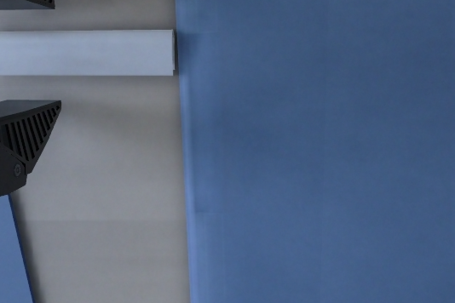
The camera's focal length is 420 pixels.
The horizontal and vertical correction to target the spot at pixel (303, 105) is 0.130 metres to the right and 0.023 metres down.
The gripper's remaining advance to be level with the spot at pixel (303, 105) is 0.007 metres.
